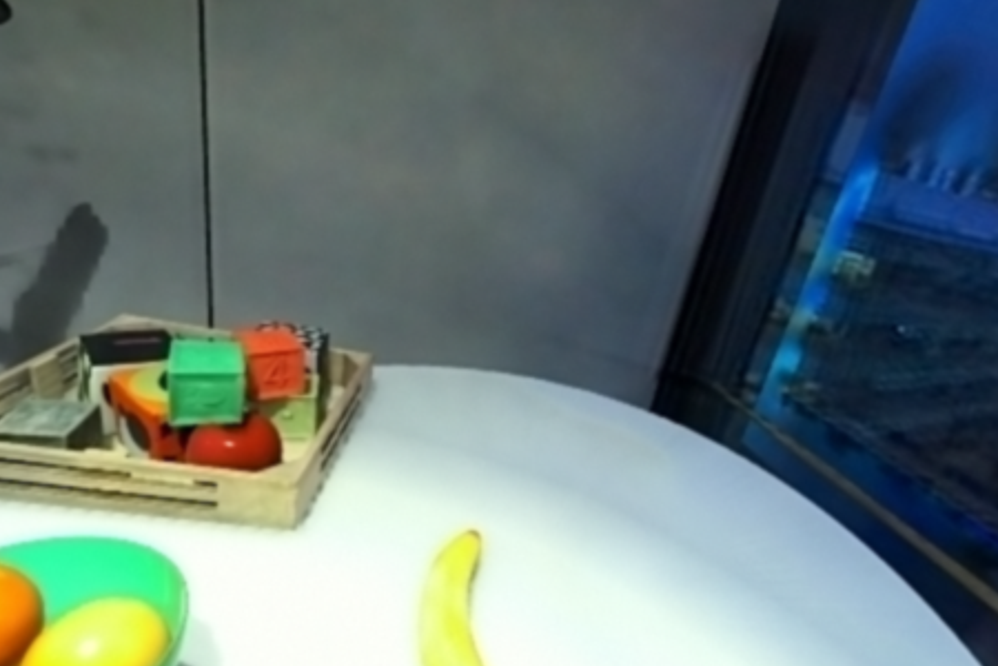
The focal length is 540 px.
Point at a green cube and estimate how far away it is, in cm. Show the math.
Pixel: (200, 367)
Edges: (206, 341), (206, 424)
Apparent size = 424 - 341 = 83 px
True size: about 7.3 cm
Distance = focal length * true size / apparent size = 540 * 7.3 / 83 = 47.5 cm
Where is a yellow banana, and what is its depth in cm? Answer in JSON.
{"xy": [455, 656], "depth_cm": 36.4}
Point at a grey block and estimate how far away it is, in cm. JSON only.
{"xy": [49, 418], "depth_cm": 45.8}
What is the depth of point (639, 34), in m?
1.012
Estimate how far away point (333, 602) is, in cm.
42.1
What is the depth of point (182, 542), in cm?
44.1
